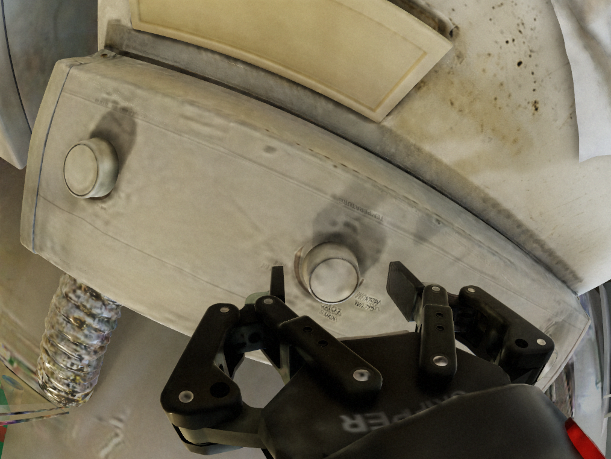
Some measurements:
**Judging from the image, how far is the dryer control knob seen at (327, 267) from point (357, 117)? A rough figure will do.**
Approx. 12 centimeters

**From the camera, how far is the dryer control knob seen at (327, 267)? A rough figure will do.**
Approx. 17 centimeters

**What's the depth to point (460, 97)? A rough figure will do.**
Approx. 16 centimeters

